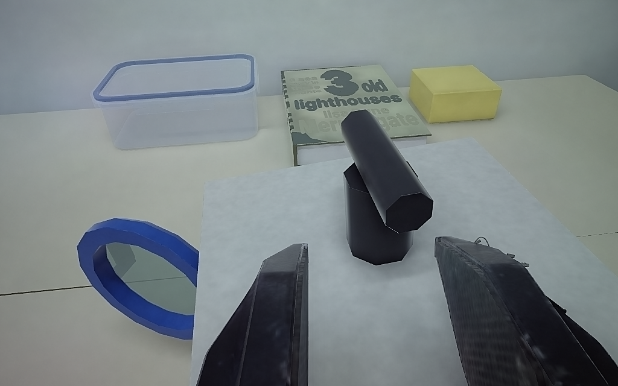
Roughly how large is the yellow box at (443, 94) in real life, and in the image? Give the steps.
Actual size ~ 13.3 cm
Opposite edges: (409, 97), (501, 90)
Apparent size = sqrt((501 - 409)**2 + (97 - 90)**2) = 92 px
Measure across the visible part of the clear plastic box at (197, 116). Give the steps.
Actual size ~ 19.1 cm
Opposite edges: (107, 126), (257, 111)
Apparent size = sqrt((257 - 107)**2 + (126 - 111)**2) = 151 px
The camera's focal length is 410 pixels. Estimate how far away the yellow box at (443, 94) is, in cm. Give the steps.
Depth = focal length * actual size / apparent size = 410 * 13.3 / 92 = 59.3 cm
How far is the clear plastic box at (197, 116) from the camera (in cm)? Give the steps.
Depth = focal length * actual size / apparent size = 410 * 19.1 / 151 = 51.9 cm
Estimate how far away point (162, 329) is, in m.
0.260
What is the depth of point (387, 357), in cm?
11.3
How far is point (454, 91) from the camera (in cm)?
55.4
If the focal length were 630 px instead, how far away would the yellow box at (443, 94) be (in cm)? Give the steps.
Depth = focal length * actual size / apparent size = 630 * 13.3 / 92 = 91.1 cm
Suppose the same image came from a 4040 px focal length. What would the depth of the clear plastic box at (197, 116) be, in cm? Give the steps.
Depth = focal length * actual size / apparent size = 4040 * 19.1 / 151 = 511.0 cm
